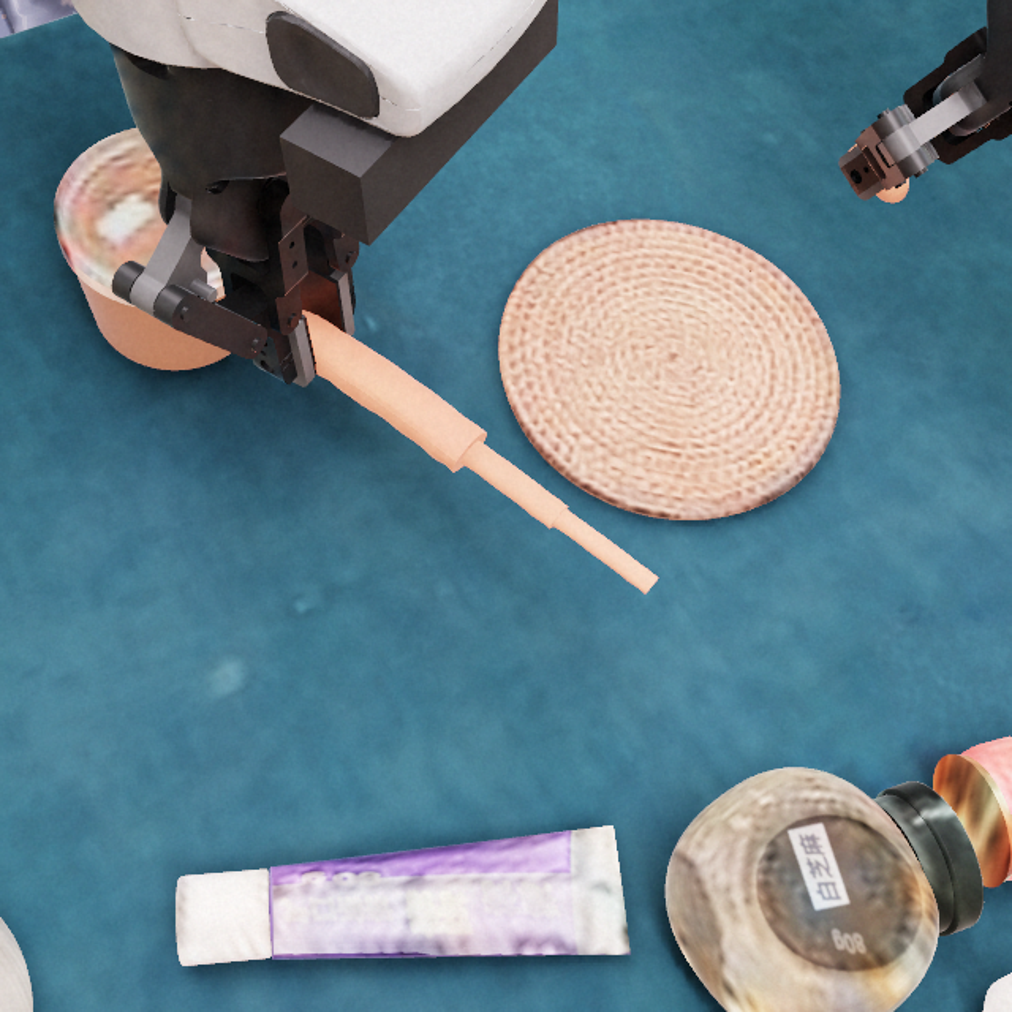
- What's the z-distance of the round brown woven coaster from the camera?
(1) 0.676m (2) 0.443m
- 1
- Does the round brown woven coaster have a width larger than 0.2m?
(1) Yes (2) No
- 2
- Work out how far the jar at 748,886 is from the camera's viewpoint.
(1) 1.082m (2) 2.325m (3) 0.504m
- 3
